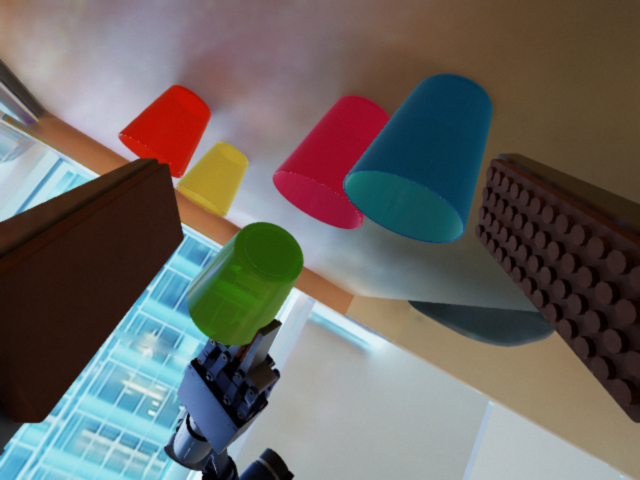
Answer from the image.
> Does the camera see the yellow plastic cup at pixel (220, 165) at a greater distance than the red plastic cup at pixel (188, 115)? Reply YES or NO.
YES.
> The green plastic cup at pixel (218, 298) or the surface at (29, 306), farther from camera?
green plastic cup at pixel (218, 298)
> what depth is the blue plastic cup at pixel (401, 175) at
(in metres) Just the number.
0.183
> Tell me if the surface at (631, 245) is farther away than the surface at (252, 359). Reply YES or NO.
NO.
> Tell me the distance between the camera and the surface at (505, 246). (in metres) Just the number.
0.077
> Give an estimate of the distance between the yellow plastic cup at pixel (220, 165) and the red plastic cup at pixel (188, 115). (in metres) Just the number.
0.089
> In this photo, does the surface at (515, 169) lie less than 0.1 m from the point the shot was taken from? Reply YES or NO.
YES.
